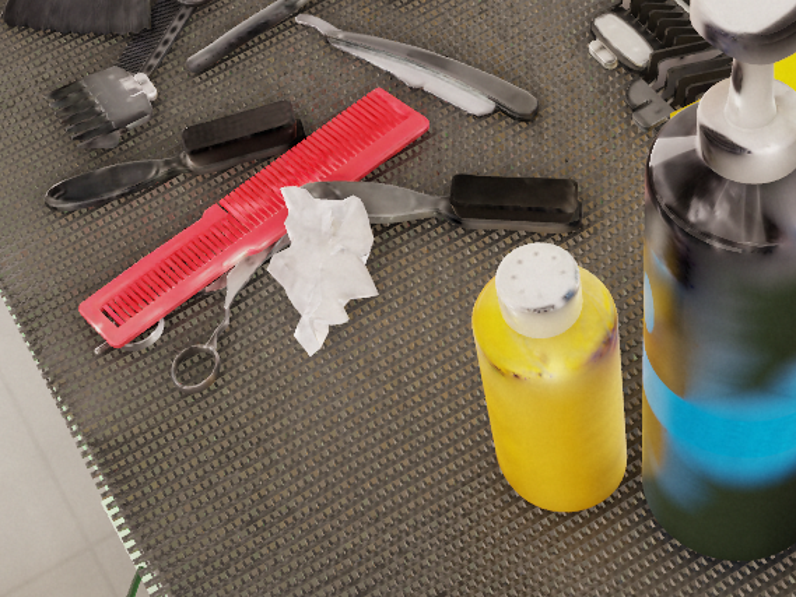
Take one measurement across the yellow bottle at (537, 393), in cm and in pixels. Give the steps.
Physical span: about 5.7 cm
Endpoints: (485, 401), (622, 382)
Apparent span = sqrt((622 - 485)^2 + (401 - 382)^2) = 138 px
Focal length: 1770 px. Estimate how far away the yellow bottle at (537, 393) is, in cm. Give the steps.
Distance from the camera = focal length * physical span / apparent span = 1770 * 5.7 / 138 = 73.1 cm
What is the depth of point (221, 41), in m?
0.992
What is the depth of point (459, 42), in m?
0.976
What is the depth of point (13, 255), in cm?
93.0
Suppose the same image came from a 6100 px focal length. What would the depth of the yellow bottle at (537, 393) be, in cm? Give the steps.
Distance from the camera = focal length * physical span / apparent span = 6100 * 5.7 / 138 = 252.0 cm
